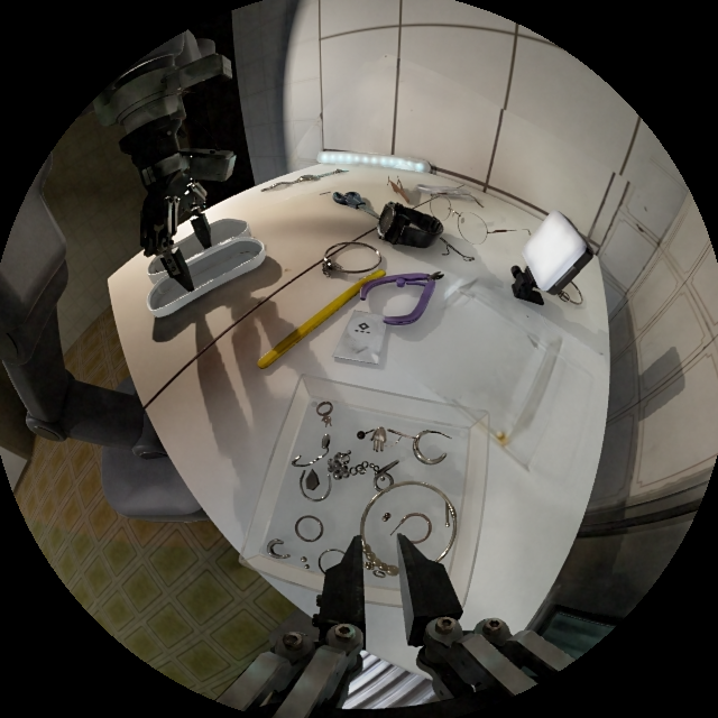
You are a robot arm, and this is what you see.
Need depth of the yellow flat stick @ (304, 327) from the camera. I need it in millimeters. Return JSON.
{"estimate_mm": 219}
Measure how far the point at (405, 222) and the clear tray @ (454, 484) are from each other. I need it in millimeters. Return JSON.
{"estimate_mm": 265}
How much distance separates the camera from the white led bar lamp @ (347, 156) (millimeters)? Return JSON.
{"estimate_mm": 520}
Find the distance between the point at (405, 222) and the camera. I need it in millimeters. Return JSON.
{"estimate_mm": 262}
